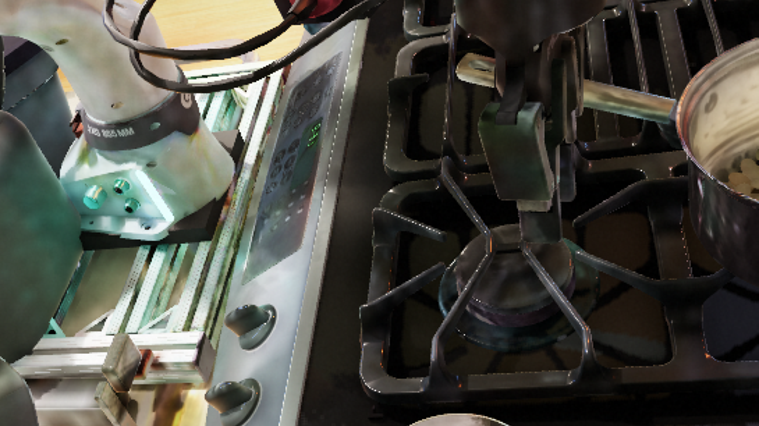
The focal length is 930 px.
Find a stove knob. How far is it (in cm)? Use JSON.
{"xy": [224, 398], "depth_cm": 73.8}
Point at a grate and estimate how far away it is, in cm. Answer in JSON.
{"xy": [669, 20], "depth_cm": 87.1}
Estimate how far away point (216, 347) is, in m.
0.979
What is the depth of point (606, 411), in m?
0.632
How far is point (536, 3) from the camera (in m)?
0.429
